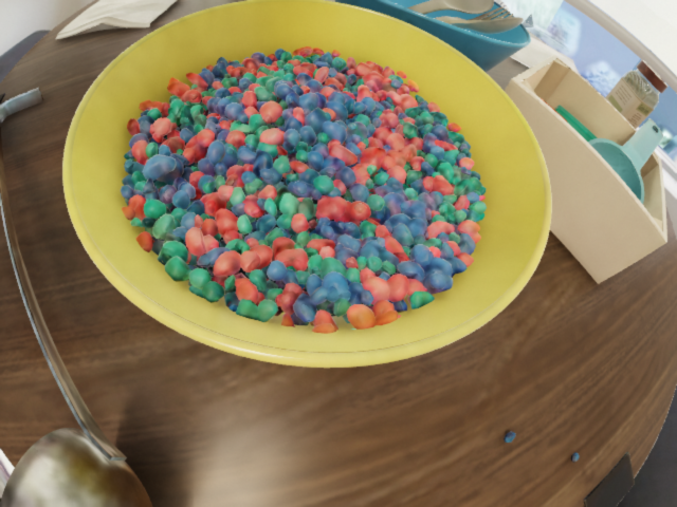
Question: From where the camera stands, is the point at 259,235 or the yellow bowl at 95,211 closer?
Answer: the yellow bowl at 95,211

Question: How far are the point at 578,167 and the yellow bowl at 95,211 from each other, in inches?
Answer: roughly 8.6in

Question: What's the distance from my viewpoint to the metal ladle at 92,471, in inches?
Answer: roughly 2.2in

Question: How far off is the metal ladle at 92,471 from the point at 507,219, in inches?
Answer: roughly 6.1in

Question: please estimate depth for the point at 507,219
Use inches.
Answer: roughly 4.4in

Question: Can you tell how far the point at 186,217 is from the camera, in inches?
Answer: roughly 3.8in

Question: What depth does the camera see the point at 16,395 at, in inches?
Answer: roughly 3.5in

